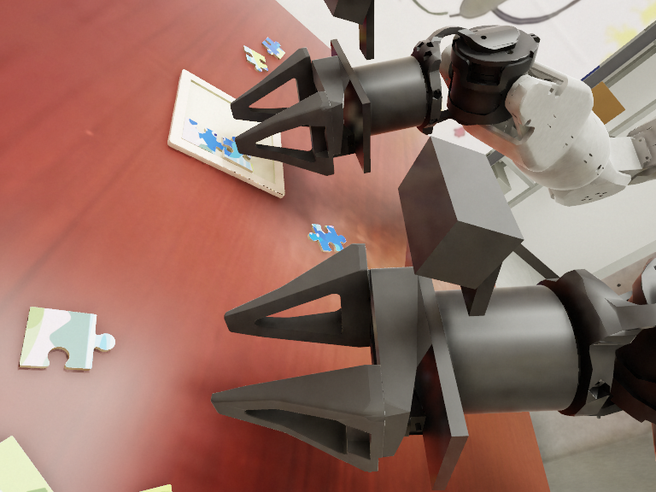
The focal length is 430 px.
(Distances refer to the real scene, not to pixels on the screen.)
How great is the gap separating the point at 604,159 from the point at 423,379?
48.9cm

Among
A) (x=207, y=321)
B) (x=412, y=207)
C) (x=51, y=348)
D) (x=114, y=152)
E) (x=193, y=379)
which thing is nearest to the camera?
(x=412, y=207)

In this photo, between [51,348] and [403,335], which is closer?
[403,335]

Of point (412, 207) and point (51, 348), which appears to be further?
point (51, 348)

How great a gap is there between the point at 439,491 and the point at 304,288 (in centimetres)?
21.7

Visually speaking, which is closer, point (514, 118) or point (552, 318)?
point (552, 318)

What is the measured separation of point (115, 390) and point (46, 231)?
96 mm

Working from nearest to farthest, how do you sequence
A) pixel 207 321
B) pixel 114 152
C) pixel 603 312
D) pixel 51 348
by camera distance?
pixel 603 312 → pixel 51 348 → pixel 207 321 → pixel 114 152

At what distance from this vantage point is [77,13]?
0.356 metres

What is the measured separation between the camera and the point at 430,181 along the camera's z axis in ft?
0.452

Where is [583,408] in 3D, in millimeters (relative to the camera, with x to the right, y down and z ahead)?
(107, 68, 182)

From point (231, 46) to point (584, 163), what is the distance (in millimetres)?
436

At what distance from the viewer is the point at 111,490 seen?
7.46 inches

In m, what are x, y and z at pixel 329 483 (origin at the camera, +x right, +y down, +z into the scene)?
(0.001, 0.144, 0.262)

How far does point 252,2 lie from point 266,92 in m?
0.342

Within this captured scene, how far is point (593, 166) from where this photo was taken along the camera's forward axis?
53.1 centimetres

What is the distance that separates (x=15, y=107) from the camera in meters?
0.267

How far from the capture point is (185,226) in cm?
30.2

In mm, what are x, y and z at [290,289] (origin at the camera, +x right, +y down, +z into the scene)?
(-18, 21, 208)

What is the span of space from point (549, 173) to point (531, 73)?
0.119 meters

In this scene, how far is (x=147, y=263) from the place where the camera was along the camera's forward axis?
26.6 cm

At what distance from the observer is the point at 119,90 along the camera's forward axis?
336 millimetres

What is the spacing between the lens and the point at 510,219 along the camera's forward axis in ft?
0.418
